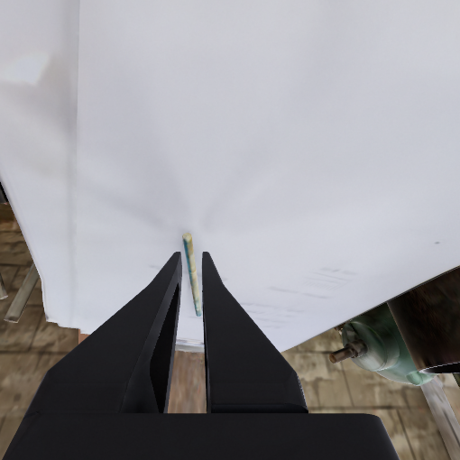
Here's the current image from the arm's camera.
What side-to-side motion aligns the claw with the point at [96, 181]? No need to be exact. Spell it out.
Four centimetres to the left.
Quick sanity check: is the thin rod closer than 1 centimetre to the end effector tips?
Nope.
How much left-right adjustment before the fingers are lined up with the point at [455, 308]? No need to be exact. Spell it out.
Twenty centimetres to the right.
Estimate the straight-line distance from the gripper tips to the point at [379, 358]. No need to be exact. Spell it out.
Forty-one centimetres.
remaining gripper advance to the point at [455, 308]? No need to be exact. Spell it out.
Three centimetres.
